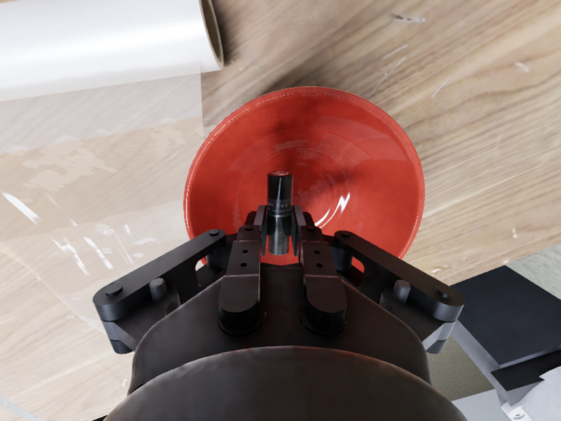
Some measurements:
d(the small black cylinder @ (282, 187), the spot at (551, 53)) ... 22.6 cm
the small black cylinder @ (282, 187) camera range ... 13.8 cm
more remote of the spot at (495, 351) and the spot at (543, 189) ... The spot at (495, 351)
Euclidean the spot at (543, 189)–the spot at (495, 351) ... 27.8 cm
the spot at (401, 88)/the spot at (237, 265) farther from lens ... The spot at (401, 88)
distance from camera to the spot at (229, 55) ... 15.2 cm
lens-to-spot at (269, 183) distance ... 14.1 cm
